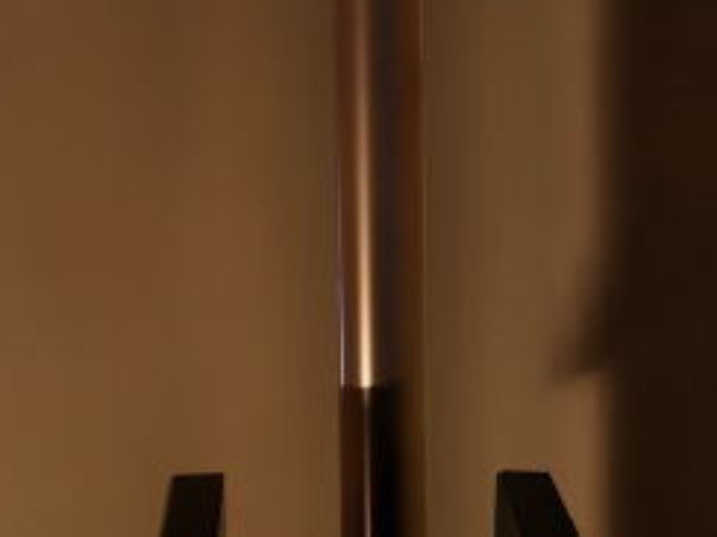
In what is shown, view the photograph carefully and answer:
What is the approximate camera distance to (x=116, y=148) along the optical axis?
0.234 metres

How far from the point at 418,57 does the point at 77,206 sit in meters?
0.049

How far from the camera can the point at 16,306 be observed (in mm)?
229

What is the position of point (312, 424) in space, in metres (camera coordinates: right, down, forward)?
(-0.006, 0.022, 0.249)

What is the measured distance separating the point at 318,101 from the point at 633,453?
7.6cm

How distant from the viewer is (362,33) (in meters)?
0.218

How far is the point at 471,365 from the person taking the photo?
26.0 centimetres

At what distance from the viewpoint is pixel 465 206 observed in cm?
25.8

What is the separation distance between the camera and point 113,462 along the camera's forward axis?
0.775 feet

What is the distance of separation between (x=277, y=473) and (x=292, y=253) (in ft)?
0.102

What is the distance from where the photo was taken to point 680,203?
0.275m

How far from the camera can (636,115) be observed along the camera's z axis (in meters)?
0.271

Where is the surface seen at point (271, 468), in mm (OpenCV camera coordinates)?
(-12, 28, 247)

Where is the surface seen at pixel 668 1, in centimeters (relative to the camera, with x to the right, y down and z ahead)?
(4.7, -4.1, 27.2)

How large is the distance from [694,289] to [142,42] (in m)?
0.098

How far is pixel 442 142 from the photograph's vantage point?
0.256m
